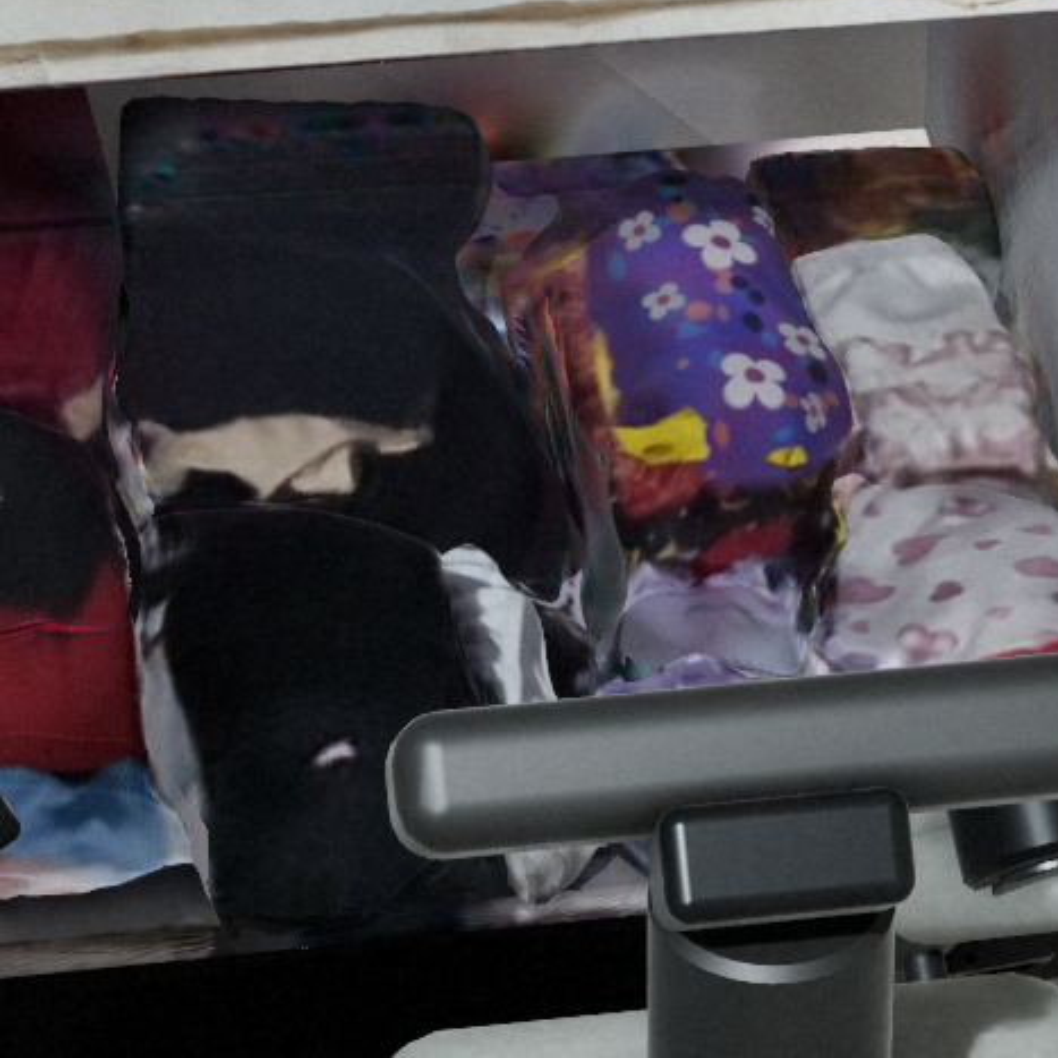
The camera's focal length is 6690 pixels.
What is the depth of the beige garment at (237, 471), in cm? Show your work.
Actual size ≈ 9.4 cm
Opposite edges: (131, 456), (375, 491)
Size in pixels = √((375 − 131)² + (491 − 456)²) = 246 px
Distance from the camera = focal length × actual size / size in pixels = 6690 × 9.4 / 246 = 255.6 cm
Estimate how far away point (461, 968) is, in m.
2.837
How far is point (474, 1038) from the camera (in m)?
1.700
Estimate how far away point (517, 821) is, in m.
1.573
